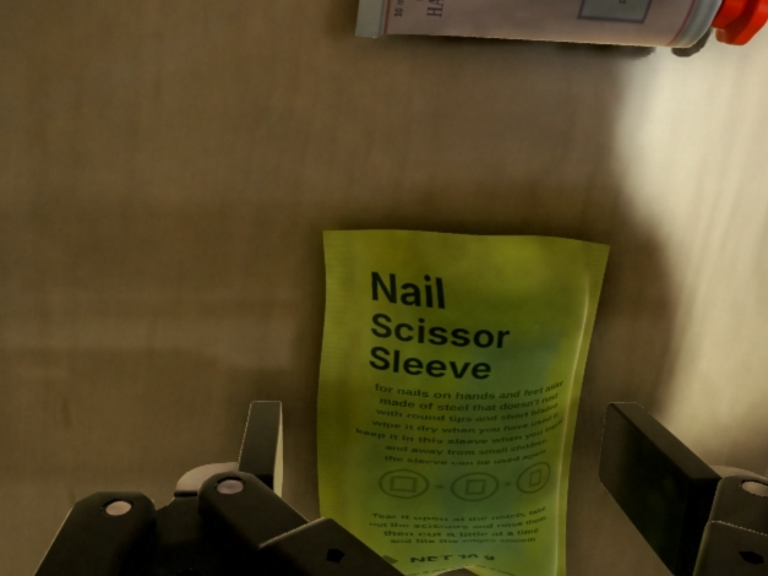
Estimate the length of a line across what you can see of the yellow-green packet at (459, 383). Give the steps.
True size ≈ 8.5 cm
Endpoints: (452, 569), (466, 234)
Apparent size = sqrt((466 - 452)^2 + (569 - 234)^2) = 335 px
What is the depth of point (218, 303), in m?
0.16
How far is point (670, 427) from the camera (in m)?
0.17
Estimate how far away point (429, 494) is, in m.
0.15
